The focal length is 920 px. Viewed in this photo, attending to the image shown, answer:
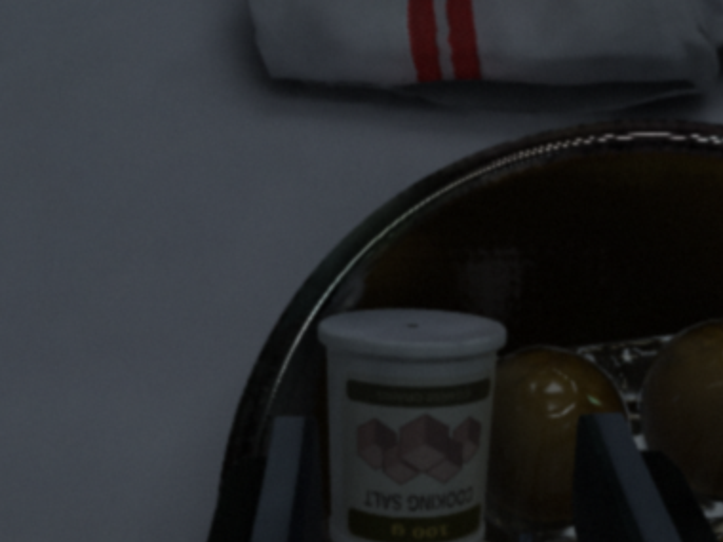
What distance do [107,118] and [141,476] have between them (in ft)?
0.50

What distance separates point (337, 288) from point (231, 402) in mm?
91

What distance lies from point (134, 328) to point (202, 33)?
0.459 feet

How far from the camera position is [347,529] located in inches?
8.39

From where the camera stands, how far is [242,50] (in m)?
0.39

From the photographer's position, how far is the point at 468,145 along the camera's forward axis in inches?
13.54

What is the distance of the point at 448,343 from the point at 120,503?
0.477 feet

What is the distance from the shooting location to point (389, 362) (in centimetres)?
20.0

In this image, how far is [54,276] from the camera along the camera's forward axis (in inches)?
13.42

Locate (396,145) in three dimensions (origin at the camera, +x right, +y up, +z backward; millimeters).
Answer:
(13, 48, -349)

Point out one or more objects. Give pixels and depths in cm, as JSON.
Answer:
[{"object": "white shaker", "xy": [410, 499], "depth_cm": 20.5}]

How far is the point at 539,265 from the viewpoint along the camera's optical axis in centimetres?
26.7

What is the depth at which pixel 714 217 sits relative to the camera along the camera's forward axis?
250mm

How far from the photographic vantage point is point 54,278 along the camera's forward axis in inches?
13.40

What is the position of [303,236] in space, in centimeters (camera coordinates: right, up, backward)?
(-2.1, 1.3, -33.4)

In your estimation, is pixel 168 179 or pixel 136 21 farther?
pixel 136 21

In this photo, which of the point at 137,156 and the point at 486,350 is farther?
the point at 137,156

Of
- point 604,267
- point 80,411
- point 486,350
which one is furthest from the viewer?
point 80,411
